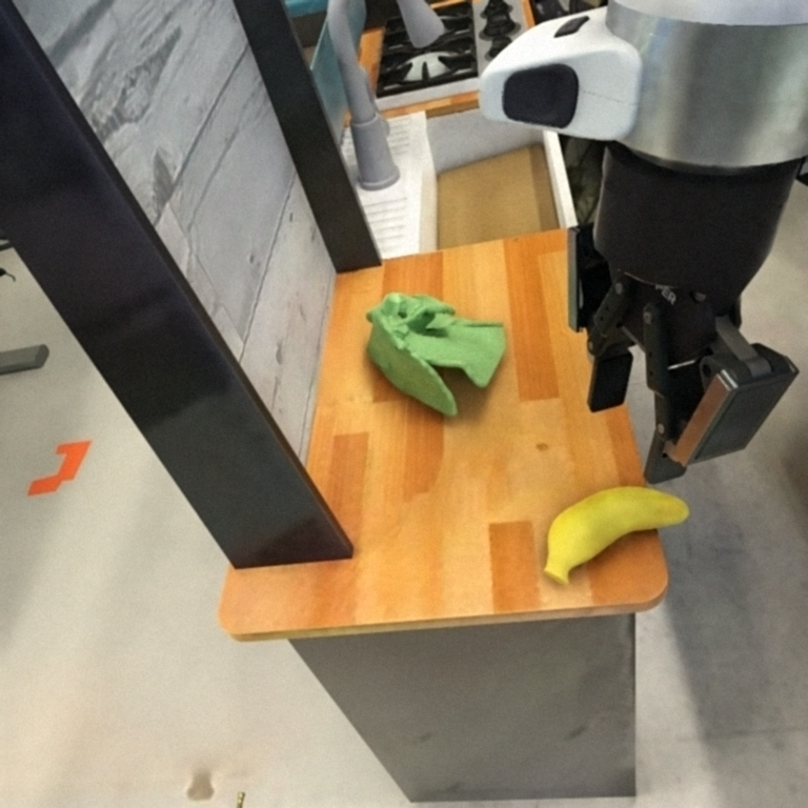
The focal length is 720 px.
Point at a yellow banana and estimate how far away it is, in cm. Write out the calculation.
Location: (573, 524)
Opposite edges: (548, 557), (663, 493)
Span in pixels = √((663 - 548)² + (557 - 493)²) = 132 px
Physical span ≈ 8.3 cm
Depth = focal length × physical span / span in pixels = 720 × 8.3 / 132 = 45.3 cm
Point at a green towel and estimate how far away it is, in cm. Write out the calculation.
Location: (405, 340)
Opposite edges: (405, 393), (449, 305)
Span in pixels = √((449 - 405)² + (393 - 305)²) = 98 px
Physical span ≈ 8.0 cm
Depth = focal length × physical span / span in pixels = 720 × 8.0 / 98 = 58.8 cm
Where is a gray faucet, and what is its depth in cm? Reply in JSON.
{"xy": [338, 13], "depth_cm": 71.3}
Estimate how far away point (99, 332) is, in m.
0.352
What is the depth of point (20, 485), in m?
1.494
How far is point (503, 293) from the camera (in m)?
0.652
